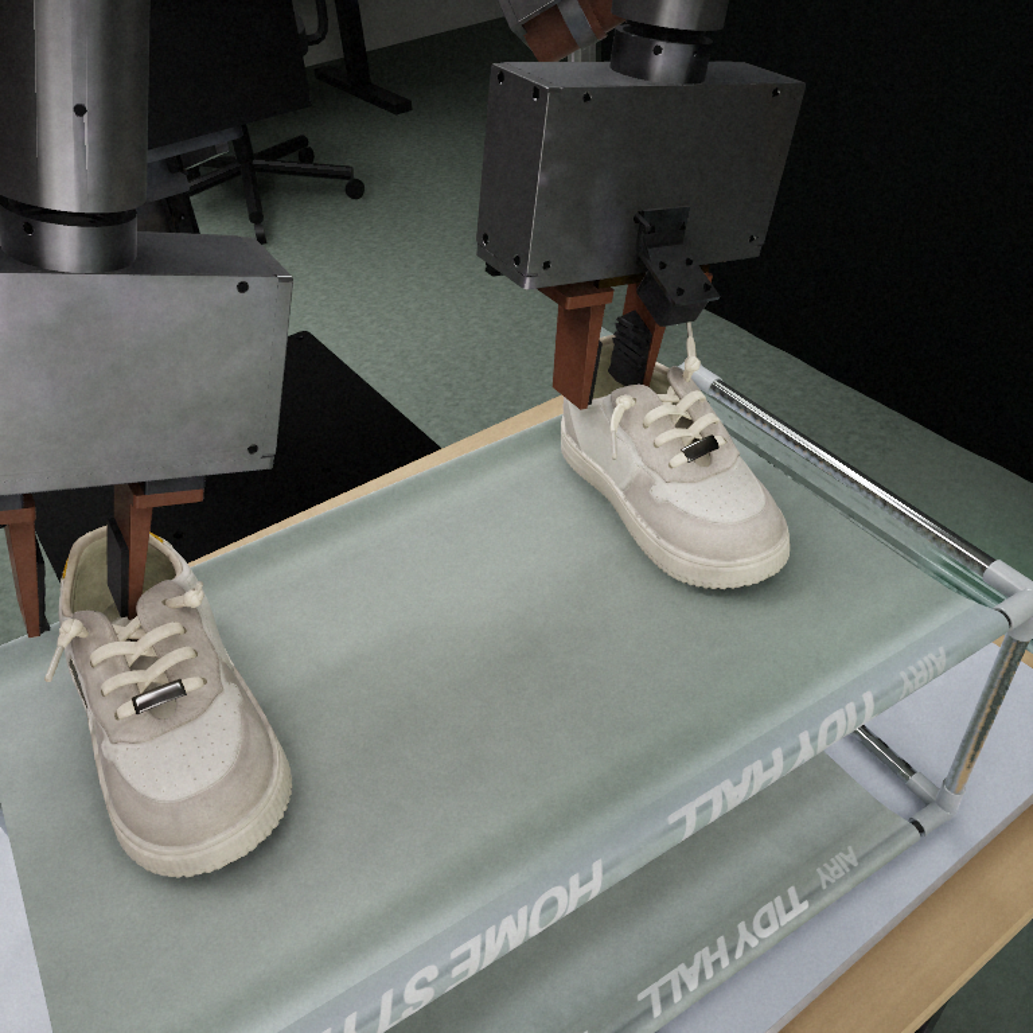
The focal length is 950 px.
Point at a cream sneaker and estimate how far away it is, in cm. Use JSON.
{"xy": [725, 513], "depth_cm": 45.7}
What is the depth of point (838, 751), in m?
0.614
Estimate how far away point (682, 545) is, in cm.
46.4
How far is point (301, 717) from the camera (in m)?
0.428
